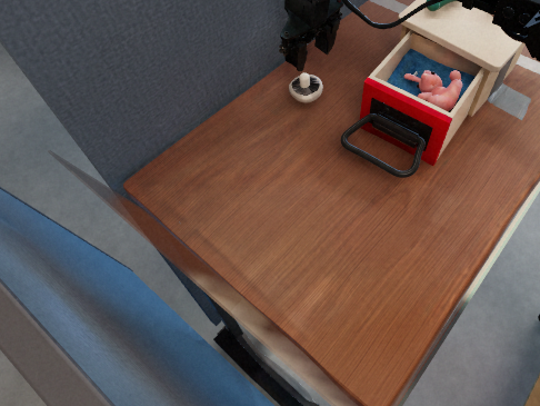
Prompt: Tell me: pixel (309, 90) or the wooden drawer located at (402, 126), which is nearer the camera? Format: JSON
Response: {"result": "wooden drawer located at (402, 126)"}

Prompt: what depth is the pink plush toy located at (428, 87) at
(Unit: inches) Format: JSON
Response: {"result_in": 19.5}

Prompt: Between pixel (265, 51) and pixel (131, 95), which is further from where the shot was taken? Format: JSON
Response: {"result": "pixel (265, 51)"}

